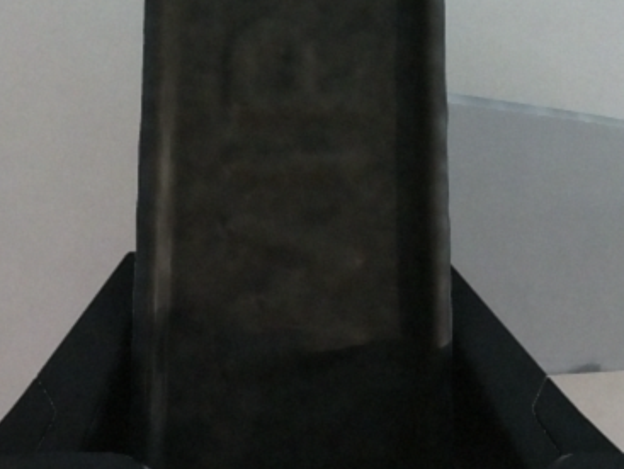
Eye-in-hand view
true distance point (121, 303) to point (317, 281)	3 centimetres
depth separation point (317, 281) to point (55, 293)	11 centimetres
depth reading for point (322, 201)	13 centimetres
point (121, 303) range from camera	13 centimetres
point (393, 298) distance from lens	13 centimetres
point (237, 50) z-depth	13 centimetres
